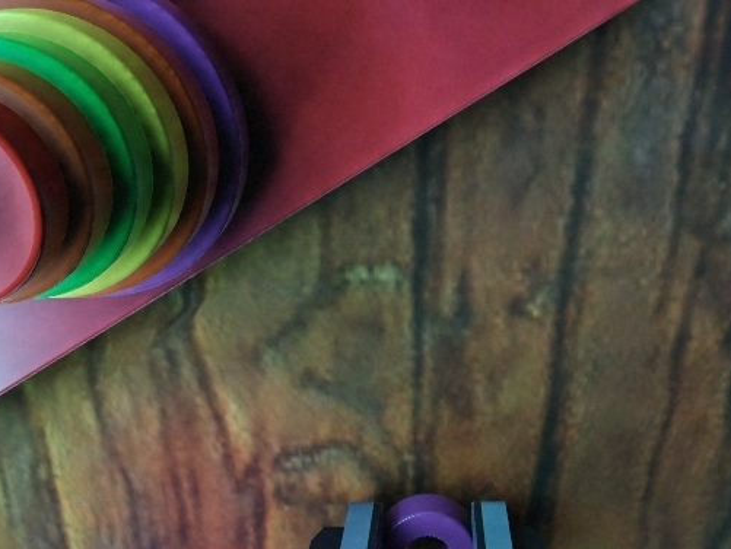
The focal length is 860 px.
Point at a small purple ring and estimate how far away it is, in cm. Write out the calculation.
Pixel: (455, 523)
Opposite edges: (382, 543), (472, 543)
Apparent span = 472 - 382 = 90 px
Real span ~ 1.9 cm
Depth = focal length * real span / apparent span = 860 * 1.9 / 90 = 18.2 cm
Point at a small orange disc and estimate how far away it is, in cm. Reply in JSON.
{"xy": [62, 113], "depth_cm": 10.4}
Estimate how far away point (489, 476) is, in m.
0.186
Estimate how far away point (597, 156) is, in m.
0.159
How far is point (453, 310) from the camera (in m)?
0.171
